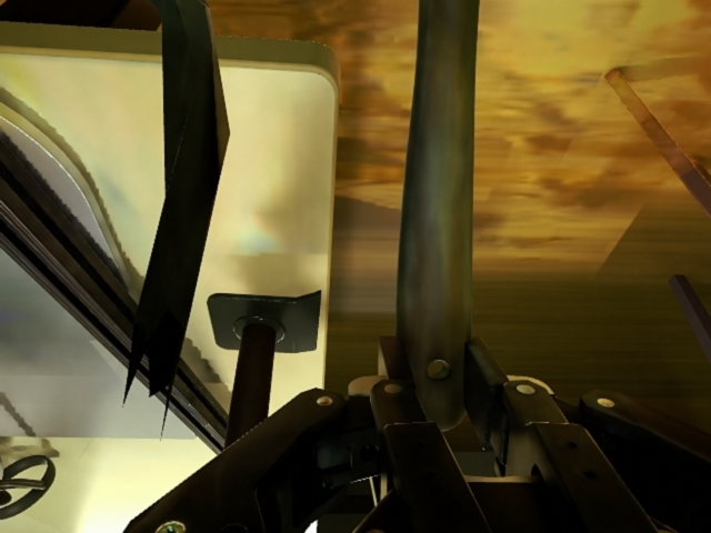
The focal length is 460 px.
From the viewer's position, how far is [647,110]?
38.84 inches

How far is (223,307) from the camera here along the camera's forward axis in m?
0.344

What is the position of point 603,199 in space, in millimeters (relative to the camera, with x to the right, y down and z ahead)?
(774, -210, 1434)

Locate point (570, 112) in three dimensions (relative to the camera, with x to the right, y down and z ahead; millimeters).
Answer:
(562, -402, 1202)

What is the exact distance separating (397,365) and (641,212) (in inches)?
64.17

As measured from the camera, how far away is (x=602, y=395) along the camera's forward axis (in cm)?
11.9

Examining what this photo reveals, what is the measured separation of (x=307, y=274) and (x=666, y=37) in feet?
3.854

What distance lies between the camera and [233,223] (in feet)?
0.931

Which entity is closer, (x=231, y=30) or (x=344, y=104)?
(x=231, y=30)

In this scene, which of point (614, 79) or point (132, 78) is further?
point (614, 79)

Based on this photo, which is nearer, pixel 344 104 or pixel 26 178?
pixel 26 178

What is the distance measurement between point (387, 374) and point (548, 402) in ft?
0.145

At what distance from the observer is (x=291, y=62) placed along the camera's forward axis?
0.683ft

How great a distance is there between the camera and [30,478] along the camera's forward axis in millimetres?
684

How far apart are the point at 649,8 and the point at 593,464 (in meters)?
1.255

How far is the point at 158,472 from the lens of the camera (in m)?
0.668

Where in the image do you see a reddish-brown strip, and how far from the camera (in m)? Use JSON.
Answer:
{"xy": [678, 160], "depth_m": 0.885}

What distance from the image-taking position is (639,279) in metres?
1.744
